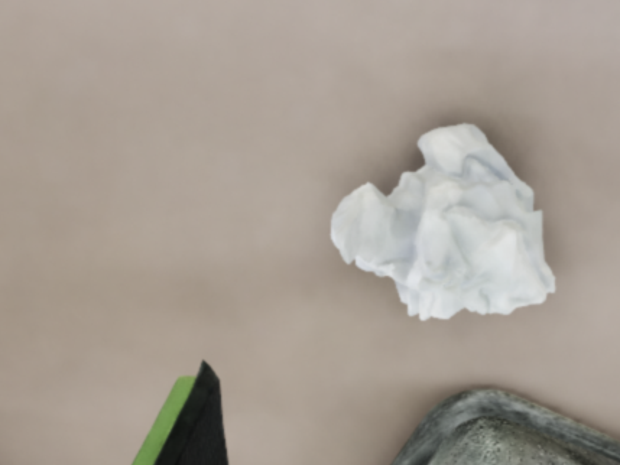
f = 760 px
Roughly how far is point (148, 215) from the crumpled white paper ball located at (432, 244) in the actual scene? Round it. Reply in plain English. The 3D distance between point (148, 215) and the crumpled white paper ball located at (432, 244) comes to 10 centimeters.
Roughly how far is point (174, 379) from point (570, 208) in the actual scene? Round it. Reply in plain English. The 3D distance between point (174, 379) and point (570, 208) comes to 15 centimeters.
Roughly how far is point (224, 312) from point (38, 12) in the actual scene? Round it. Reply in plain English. The 3D distance between point (224, 312) and point (38, 12) comes to 11 centimeters.
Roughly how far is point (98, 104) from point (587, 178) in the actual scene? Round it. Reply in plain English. The 3D distance between point (98, 104) and point (587, 178) comes to 15 centimeters.
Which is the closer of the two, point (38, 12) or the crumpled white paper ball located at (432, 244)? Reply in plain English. Out of point (38, 12) and the crumpled white paper ball located at (432, 244), closest to the camera is the crumpled white paper ball located at (432, 244).
